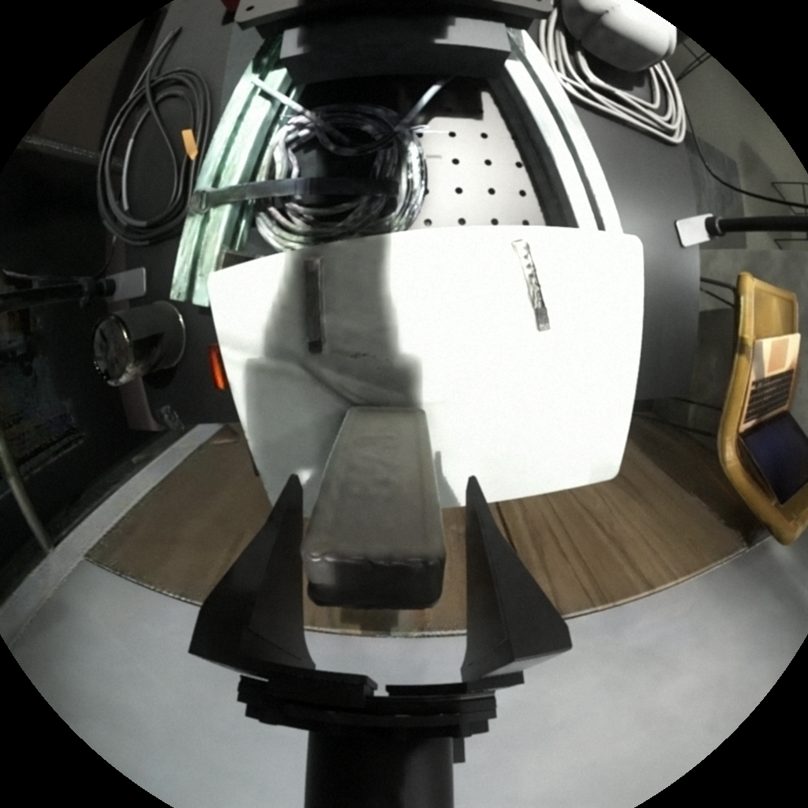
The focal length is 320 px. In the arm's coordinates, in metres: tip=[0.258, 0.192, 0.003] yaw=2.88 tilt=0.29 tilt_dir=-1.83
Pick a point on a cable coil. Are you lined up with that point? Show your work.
Cable coil: pixel (615, 114)
Spot straight below the gripper: (389, 415)
Gap right in the picture ≈ 0.205 m
Gap up in the picture ≈ 0.277 m
Picture right, in the arm's axes = (cos(yaw), sin(yaw)) = (cos(2.88), sin(2.88)) = (-0.966, 0.259)
Picture up, in the arm's axes = (-sin(yaw), cos(yaw)) = (-0.259, -0.966)
Move = gap right × picture right + gap up × picture up = 0.205 × (-0.966, 0.259) + 0.277 × (-0.259, -0.966) = (-0.270, -0.214) m
Target = tip + move = (0.258, 0.192) + (-0.270, -0.214) = (-0.012, -0.022) m
Length of the move = √((-0.270)² + (-0.214)²) = 0.345 m
Lined up (within 0.02 m)? 0.345 ≥ 0.02, so no
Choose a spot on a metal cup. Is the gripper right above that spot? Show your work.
Metal cup: pixel (132, 335)
Spot straight below the gripper: (389, 415)
Gap right in the picture ≈ -0.196 m
Gap up in the picture ≈ 0.067 m
Picture right, in the arm's axes = (cos(yaw), sin(yaw)) = (cos(2.88), sin(2.88)) = (-0.966, 0.259)
Picture up, in the arm's axes = (-sin(yaw), cos(yaw)) = (-0.259, -0.966)
Move = gap right × picture right + gap up × picture up = -0.196 × (-0.966, 0.259) + 0.067 × (-0.259, -0.966) = (0.172, -0.115) m
Target = tip + move = (0.258, 0.192) + (0.172, -0.115) = (0.430, 0.077) m
Length of the move = √(0.172² + (-0.115)²) = 0.207 m
Lined up (within 0.02 m)? 0.207 ≥ 0.02, so no
